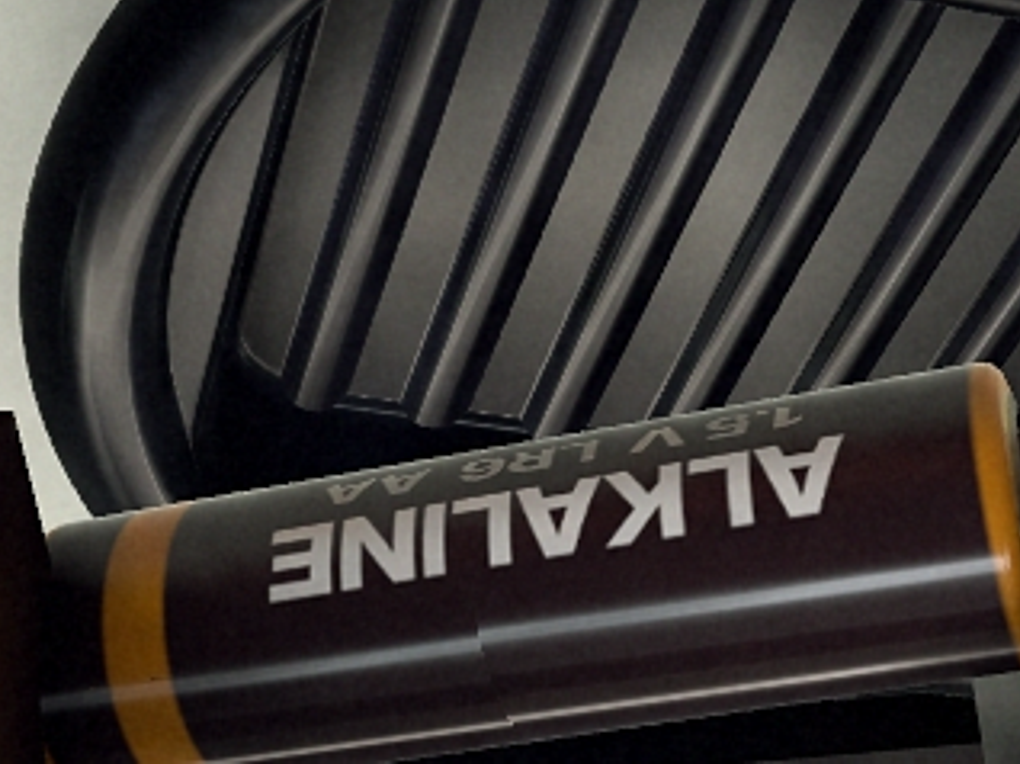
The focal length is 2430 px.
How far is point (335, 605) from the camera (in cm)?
11.3
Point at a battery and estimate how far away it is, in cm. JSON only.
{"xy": [704, 614], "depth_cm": 10.9}
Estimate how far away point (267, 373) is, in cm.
33.8
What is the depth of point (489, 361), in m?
0.337
